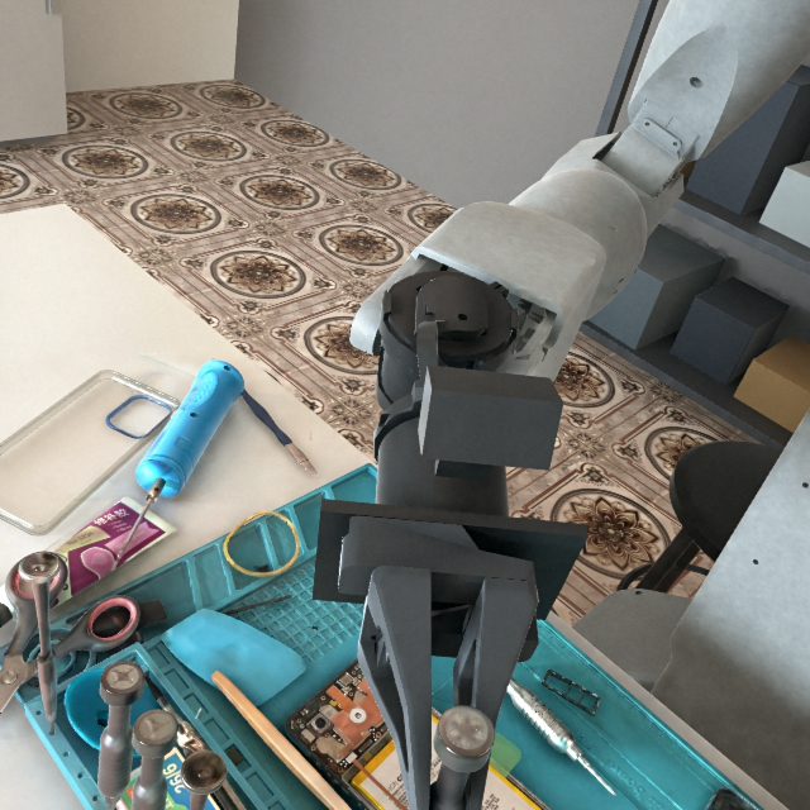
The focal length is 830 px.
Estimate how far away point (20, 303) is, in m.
0.758
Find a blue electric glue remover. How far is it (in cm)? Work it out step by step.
Pixel: (211, 381)
Edge pixels: (146, 452), (188, 478)
Span in the image = sqrt((188 - 146)^2 + (478 - 452)^2) = 49 px
Actual span: about 3.5 cm
Distance = focal length * actual span / span in the image = 830 * 3.5 / 49 = 59.3 cm
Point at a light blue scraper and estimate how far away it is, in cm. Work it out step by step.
Pixel: (211, 634)
Edge pixels: (176, 625), (285, 686)
Span in the image = sqrt((285 - 176)^2 + (686 - 625)^2) = 125 px
Actual span: about 7.7 cm
Distance = focal length * actual span / span in the image = 830 * 7.7 / 125 = 51.1 cm
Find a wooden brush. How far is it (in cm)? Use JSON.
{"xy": [276, 741], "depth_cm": 45.4}
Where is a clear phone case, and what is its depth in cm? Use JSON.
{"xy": [90, 454], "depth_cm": 62.1}
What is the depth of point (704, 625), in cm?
65.3
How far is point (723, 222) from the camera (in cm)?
192.2
